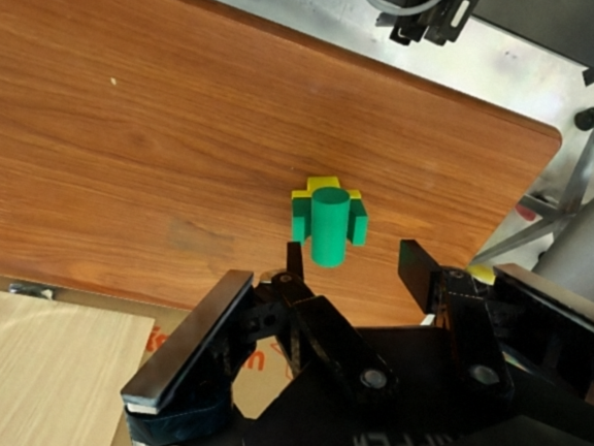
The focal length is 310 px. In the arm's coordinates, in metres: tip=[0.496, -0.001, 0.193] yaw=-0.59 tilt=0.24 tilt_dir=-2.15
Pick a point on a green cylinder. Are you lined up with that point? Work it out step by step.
Green cylinder: at (326, 203)
Going straight down, the gripper lands at: (323, 156)
Error right in the image ~ -0.005 m
Error up in the image ~ -0.003 m
Image right, in the arm's axes = (cos(yaw), sin(yaw)) = (cos(-0.59), sin(-0.59)) = (0.831, -0.556)
Image up, in the arm's axes = (-sin(yaw), cos(yaw)) = (0.556, 0.831)
Move = error right * image right + error up * image up = -0.005 * (0.831, -0.556) + (-0.003) * (0.556, 0.831) = (-0.006, 0.000) m
Target = tip + move = (0.496, -0.001) + (-0.006, 0.000) = (0.490, -0.001) m
Distance to move = sqrt((-0.006)**2 + 0.000**2) = 0.006 m
Lined up (within 0.02 m)? 0.006 < 0.02, so yes
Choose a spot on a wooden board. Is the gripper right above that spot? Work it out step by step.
Wooden board: at (46, 370)
Going straight down, the gripper lands at: (323, 156)
Error right in the image ~ -0.322 m
Error up in the image ~ -0.233 m
Image right, in the arm's axes = (cos(yaw), sin(yaw)) = (cos(-0.59), sin(-0.59)) = (0.831, -0.556)
Image up, in the arm's axes = (-sin(yaw), cos(yaw)) = (0.556, 0.831)
Move = error right * image right + error up * image up = -0.322 * (0.831, -0.556) + (-0.233) * (0.556, 0.831) = (-0.397, -0.015) m
Target = tip + move = (0.496, -0.001) + (-0.397, -0.015) = (0.099, -0.016) m
Distance to move = sqrt((-0.397)**2 + (-0.015)**2) = 0.397 m
Lined up (within 0.02 m)? 0.397 >= 0.02, so no
